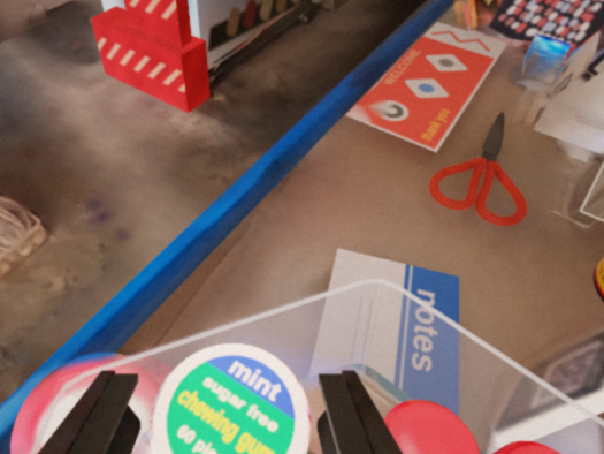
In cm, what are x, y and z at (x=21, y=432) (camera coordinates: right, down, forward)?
(-17.0, 12.4, 25.6)

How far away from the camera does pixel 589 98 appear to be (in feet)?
2.225

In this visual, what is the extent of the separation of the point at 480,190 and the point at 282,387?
0.517m

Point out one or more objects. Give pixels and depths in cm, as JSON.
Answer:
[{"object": "small blue box", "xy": [541, 53], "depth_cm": 77.9}, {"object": "chewing gum tub", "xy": [228, 399], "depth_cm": 14.5}, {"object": "orange notice", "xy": [435, 60], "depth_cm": 81.9}, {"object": "orange scissors", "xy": [494, 137], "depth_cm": 67.6}]

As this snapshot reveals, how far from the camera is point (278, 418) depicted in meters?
0.143

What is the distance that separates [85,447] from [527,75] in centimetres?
86.7

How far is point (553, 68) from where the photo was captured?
30.42 inches

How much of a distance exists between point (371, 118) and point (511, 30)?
1.271 ft

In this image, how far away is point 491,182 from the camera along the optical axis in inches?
24.07

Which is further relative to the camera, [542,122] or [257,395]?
[542,122]

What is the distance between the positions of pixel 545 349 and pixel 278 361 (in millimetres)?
301

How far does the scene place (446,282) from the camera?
1.670 ft

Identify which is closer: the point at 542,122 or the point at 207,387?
the point at 207,387

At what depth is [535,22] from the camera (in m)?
0.862

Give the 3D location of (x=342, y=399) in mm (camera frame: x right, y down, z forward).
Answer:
(11, 49, 131)

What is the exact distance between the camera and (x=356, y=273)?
1.658 ft

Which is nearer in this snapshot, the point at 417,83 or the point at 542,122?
the point at 542,122

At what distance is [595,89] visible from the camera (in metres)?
0.662
